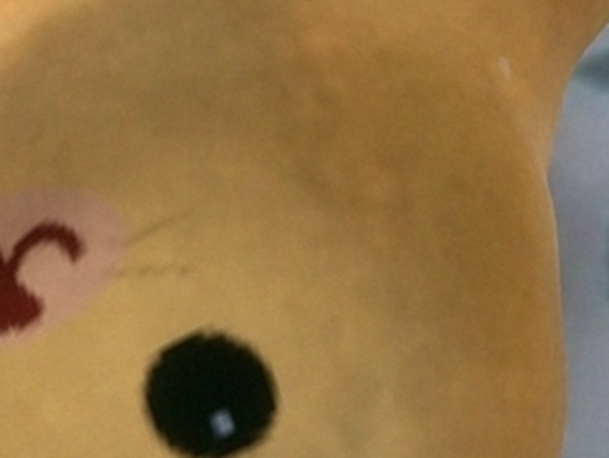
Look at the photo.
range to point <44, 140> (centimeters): 13.0
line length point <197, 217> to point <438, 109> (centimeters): 3.0
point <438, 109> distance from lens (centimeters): 13.4
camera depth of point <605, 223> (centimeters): 23.3
